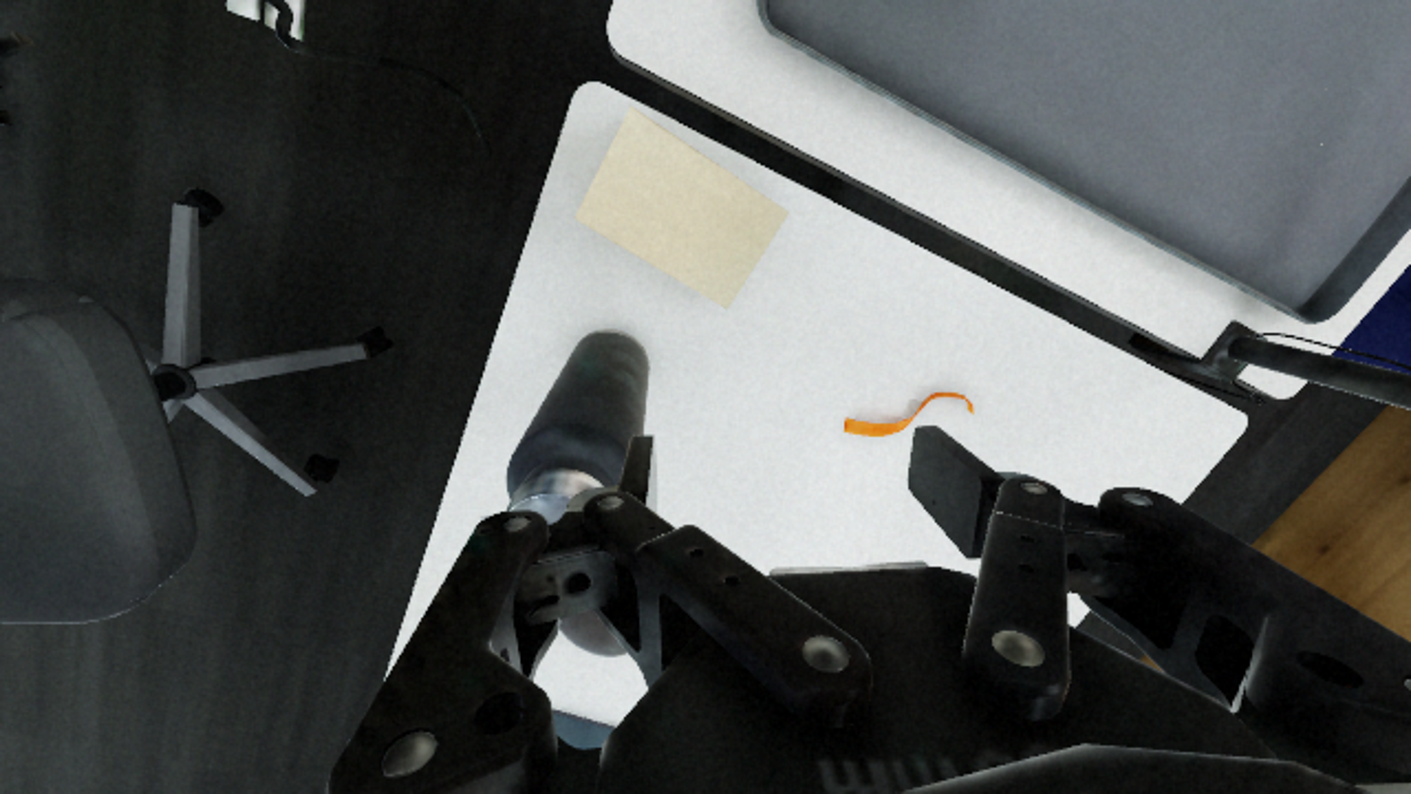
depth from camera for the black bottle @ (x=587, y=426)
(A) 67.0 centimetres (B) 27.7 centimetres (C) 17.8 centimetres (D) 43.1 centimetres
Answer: B
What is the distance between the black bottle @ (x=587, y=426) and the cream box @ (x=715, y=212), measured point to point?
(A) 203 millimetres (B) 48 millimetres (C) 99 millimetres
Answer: A
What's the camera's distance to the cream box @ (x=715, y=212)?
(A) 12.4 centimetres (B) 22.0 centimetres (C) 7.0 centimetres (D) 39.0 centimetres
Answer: D
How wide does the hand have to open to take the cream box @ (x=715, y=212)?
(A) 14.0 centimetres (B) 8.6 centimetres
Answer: B
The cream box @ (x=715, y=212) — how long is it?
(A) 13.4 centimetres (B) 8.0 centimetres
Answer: A
